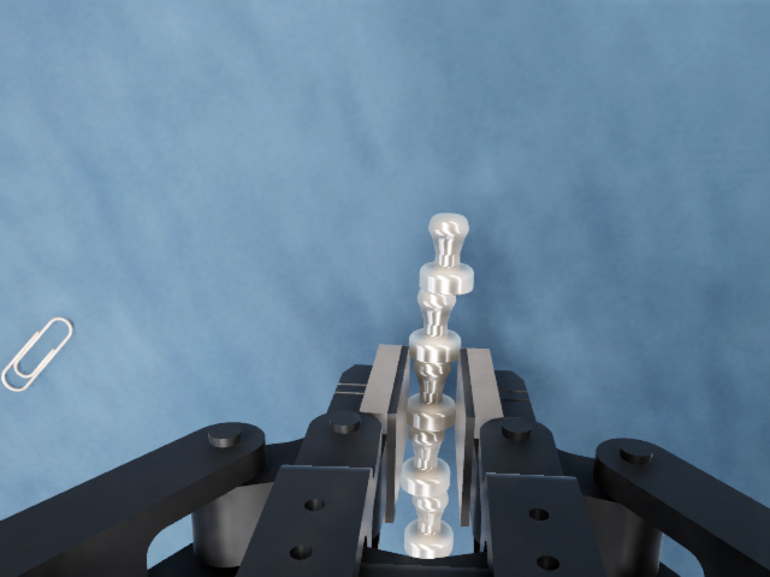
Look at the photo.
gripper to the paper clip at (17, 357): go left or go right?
Left.
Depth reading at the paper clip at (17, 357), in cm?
19.0cm.
